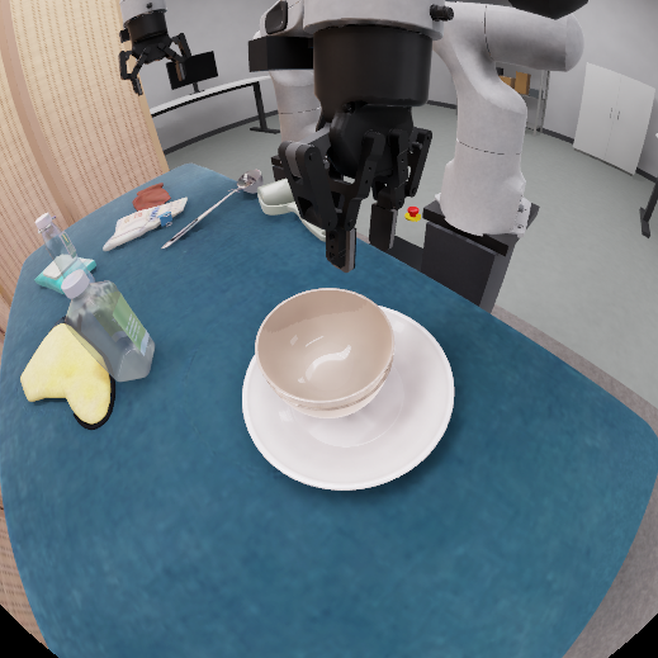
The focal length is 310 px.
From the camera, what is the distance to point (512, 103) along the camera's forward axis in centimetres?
29.2

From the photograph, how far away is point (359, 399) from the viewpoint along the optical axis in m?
0.239

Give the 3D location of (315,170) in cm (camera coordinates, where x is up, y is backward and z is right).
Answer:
(8.6, -15.4, -0.8)

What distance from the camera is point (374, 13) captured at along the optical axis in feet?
0.307

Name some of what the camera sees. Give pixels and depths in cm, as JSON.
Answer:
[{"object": "clear bottle", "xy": [93, 330], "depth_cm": 27.1}, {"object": "silver metal ladle", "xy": [252, 179], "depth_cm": 66.0}, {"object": "beige bowl", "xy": [321, 354], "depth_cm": 31.8}, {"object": "white sugar bag", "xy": [133, 227], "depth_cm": 58.3}]

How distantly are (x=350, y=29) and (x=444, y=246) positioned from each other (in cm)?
45.4

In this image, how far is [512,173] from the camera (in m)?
0.376

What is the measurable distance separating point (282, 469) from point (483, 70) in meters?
0.538

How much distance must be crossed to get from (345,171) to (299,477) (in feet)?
0.758

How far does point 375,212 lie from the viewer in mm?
242

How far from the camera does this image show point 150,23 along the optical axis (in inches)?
11.36

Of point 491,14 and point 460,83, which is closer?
point 491,14

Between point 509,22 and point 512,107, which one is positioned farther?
point 512,107

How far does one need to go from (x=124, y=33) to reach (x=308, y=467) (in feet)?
2.601

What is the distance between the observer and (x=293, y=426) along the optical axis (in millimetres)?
292

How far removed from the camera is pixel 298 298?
29.4 cm

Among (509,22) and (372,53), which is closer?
(372,53)

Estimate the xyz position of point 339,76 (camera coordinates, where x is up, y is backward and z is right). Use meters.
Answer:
(0.136, -0.129, 0.005)
